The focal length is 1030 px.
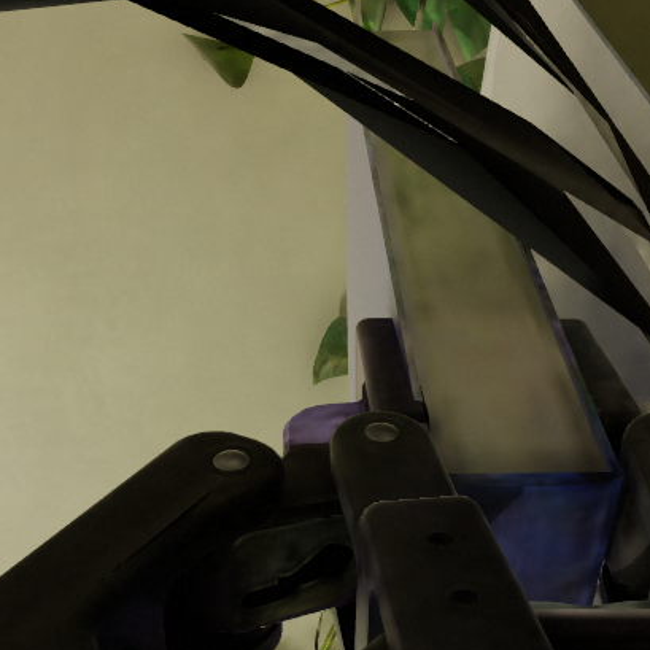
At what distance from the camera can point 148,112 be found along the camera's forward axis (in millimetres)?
588

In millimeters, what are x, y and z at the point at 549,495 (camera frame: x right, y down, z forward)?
(27, 20, 123)

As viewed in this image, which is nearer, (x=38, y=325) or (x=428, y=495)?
(x=428, y=495)

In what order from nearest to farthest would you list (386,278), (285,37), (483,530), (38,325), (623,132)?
(285,37) < (483,530) < (386,278) < (623,132) < (38,325)

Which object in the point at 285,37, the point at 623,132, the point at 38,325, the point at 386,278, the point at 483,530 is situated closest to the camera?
the point at 285,37

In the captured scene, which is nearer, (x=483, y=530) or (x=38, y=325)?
(x=483, y=530)

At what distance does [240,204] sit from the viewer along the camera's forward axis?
62.2 cm

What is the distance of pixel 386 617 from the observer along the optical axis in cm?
8.9

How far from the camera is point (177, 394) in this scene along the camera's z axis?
27.56 inches

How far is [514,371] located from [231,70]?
0.420 m

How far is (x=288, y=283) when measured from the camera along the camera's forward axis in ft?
2.148

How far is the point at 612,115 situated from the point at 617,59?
12mm

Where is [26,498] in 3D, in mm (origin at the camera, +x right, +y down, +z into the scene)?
(-218, 126, 746)

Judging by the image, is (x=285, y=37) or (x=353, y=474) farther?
(x=353, y=474)

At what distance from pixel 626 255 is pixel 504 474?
11.4 centimetres

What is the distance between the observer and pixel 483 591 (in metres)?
0.087

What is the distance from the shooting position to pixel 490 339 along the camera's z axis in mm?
150

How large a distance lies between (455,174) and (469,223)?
133 millimetres

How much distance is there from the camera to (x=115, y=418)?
70.9 cm

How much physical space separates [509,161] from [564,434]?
0.089 meters

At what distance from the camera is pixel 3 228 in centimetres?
62.4

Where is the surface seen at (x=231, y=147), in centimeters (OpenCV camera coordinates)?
(-5.3, -10.1, 60.2)

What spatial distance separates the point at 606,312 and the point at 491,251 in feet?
0.245
